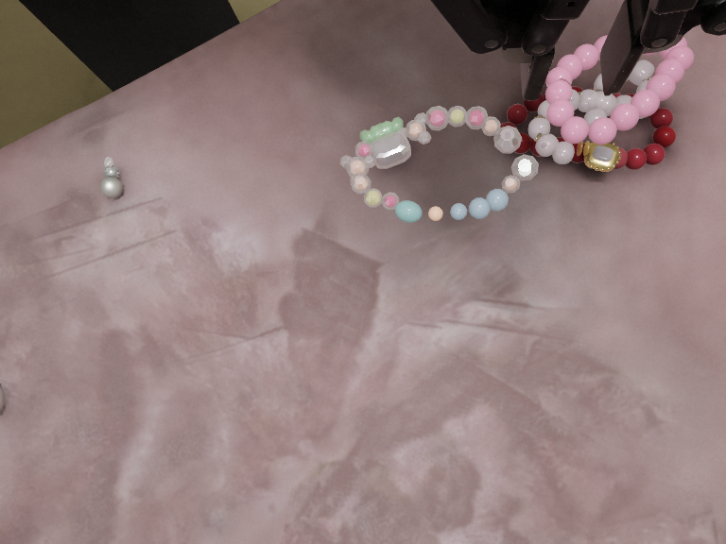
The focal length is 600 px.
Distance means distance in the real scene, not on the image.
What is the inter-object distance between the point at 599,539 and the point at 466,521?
0.06m

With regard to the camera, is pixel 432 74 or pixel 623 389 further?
pixel 432 74

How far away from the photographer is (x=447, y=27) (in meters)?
0.32

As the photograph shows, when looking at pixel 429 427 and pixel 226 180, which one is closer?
pixel 429 427

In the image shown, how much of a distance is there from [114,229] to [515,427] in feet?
0.74

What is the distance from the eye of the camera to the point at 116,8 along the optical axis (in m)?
0.50

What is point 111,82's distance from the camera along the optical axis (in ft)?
2.10

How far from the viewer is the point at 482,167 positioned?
0.992 ft

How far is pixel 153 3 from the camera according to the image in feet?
1.69

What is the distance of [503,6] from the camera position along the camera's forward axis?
0.21 metres

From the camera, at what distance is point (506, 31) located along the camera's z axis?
21.0 cm

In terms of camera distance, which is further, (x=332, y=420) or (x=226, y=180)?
(x=226, y=180)

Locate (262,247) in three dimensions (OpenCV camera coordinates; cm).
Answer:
(-5.2, -1.2, 30.8)

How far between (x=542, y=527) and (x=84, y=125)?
1.052 feet

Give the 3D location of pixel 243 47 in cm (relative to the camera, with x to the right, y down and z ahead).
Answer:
(-6.8, -12.8, 34.3)

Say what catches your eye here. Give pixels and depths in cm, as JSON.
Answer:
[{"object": "colourful charm bracelet", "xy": [381, 144], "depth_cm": 30.0}, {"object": "white bead bracelet", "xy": [545, 148], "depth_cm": 28.1}, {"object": "small pearl earring", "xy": [112, 181], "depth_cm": 31.6}, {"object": "red bead bracelet", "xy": [657, 121], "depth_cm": 28.7}, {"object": "pink bead bracelet", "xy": [623, 114], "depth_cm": 26.8}]

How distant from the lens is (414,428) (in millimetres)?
276

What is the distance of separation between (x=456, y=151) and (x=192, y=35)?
393mm
